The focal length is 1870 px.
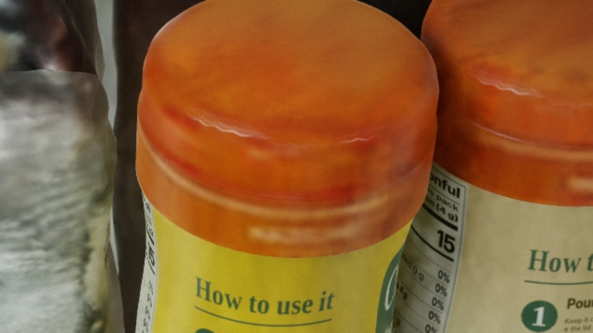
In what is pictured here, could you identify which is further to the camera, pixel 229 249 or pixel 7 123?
pixel 7 123

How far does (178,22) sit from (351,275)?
77 millimetres

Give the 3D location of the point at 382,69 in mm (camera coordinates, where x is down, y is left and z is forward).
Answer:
(-24, -21, 456)

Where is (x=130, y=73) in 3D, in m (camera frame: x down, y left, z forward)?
(-0.029, 0.052, 0.584)

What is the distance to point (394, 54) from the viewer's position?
18.21 inches

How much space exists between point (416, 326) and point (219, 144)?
106 millimetres

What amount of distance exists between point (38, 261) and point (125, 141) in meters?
0.086

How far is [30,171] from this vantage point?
50.1cm

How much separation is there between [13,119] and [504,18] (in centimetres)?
13.2

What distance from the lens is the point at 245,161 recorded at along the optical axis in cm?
43.7

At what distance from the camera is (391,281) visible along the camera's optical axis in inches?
19.22

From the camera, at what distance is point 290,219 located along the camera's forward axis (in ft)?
1.457

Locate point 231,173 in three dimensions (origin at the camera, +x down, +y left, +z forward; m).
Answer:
(0.002, 0.015, 0.440)

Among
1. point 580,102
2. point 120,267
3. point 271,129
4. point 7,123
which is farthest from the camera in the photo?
point 120,267

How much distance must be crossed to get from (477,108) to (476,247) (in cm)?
4.1

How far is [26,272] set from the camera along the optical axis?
0.519 metres

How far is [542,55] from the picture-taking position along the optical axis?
473 mm

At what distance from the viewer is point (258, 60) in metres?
0.455

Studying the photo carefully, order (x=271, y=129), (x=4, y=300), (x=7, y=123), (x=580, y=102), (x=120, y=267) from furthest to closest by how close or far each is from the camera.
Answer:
(x=120, y=267)
(x=4, y=300)
(x=7, y=123)
(x=580, y=102)
(x=271, y=129)

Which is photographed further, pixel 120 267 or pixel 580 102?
pixel 120 267

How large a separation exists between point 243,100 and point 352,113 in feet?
0.085

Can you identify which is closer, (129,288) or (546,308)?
(546,308)

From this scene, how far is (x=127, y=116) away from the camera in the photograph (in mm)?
592
